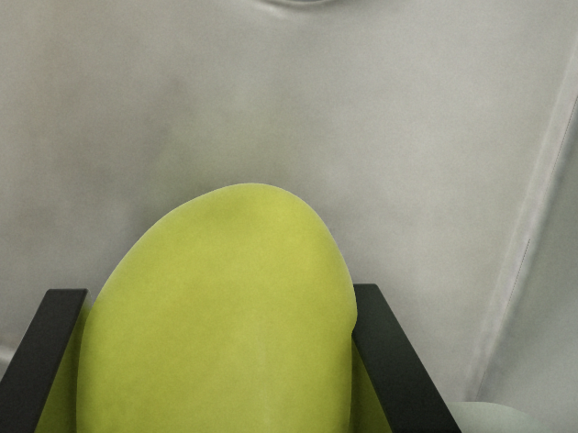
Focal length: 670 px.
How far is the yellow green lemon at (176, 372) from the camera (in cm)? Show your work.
Physical size ≈ 3.5 cm
Endpoints: (78, 366), (351, 385)
Size in the image = √((351 - 78)² + (385 - 366)²) = 274 px
Depth = focal length × physical size / size in the image = 670 × 3.5 / 274 = 8.6 cm
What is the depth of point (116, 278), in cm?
9.0
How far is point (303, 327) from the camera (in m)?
0.08
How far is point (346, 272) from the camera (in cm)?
8.9
